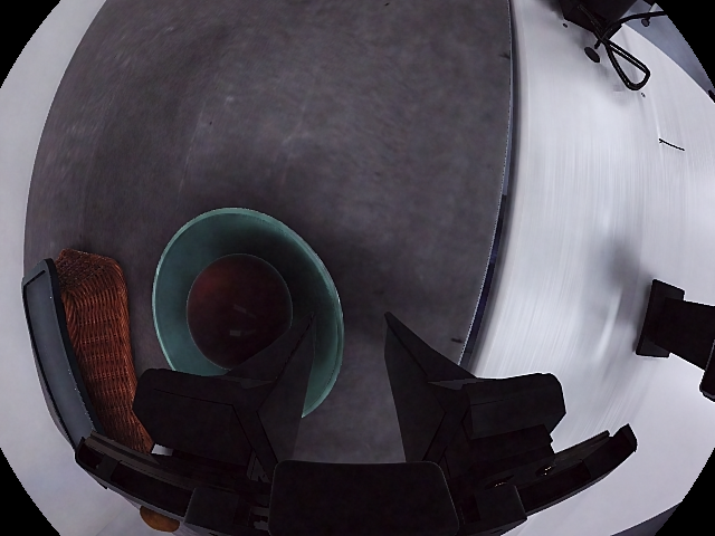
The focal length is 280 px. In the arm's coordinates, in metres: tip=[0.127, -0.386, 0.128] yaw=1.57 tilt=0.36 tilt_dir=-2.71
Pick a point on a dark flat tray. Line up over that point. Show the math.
Dark flat tray: pixel (54, 335)
Spot straight below the gripper: (361, 303)
Error right in the image: about -0.305 m
Error up in the image: about -0.047 m
Image right, in the arm's axes = (cos(yaw), sin(yaw)) = (cos(1.57), sin(1.57)) = (0.001, 1.000)
Image up, in the arm's axes = (-sin(yaw), cos(yaw)) = (-1.000, 0.001)
Move = error right * image right + error up * image up = -0.305 * (0.001, 1.000) + (-0.047) * (-1.000, 0.001) = (0.047, -0.305) m
Goal = tip + move = (0.127, -0.386) + (0.047, -0.305) = (0.174, -0.691) m
Distance to move = sqrt(0.047^2 + (-0.305)^2) = 0.309 m
Lined up before moving (within 0.02 m)? 0.309 >= 0.02, so no
